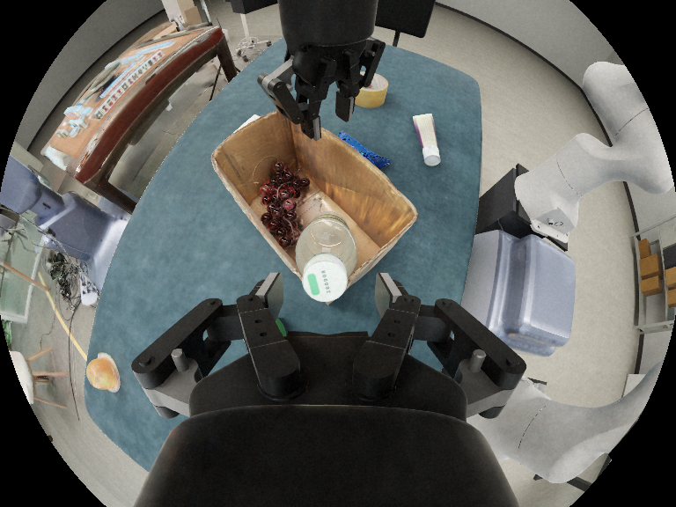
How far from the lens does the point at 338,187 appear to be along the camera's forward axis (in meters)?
0.35

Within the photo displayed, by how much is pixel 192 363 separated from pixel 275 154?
1.117 ft

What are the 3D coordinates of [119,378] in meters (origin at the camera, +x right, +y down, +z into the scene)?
(-0.465, 0.265, 0.297)

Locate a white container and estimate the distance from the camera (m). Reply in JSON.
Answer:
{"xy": [423, 122], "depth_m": 0.452}

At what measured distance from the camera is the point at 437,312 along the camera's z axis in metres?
0.10

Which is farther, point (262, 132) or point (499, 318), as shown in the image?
point (499, 318)

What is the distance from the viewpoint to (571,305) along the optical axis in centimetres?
34.6

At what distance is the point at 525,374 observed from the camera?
3.297ft

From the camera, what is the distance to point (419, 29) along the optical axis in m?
0.88

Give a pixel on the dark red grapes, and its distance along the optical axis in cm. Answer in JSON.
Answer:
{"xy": [290, 231], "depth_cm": 37.3}

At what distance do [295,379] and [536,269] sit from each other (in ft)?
1.71

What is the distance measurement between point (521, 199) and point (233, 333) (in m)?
0.60

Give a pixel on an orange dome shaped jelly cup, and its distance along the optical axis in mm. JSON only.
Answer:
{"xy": [101, 371], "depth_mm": 265}

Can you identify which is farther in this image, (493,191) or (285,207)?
(493,191)

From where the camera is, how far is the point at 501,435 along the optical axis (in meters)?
0.22

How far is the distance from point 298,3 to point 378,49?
0.12 meters

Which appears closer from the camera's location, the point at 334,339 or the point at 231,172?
the point at 334,339

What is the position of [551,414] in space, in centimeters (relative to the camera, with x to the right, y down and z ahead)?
(28.5, 21.5, 16.9)

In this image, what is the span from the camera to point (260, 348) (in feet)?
0.21

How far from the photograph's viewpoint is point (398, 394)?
56 millimetres
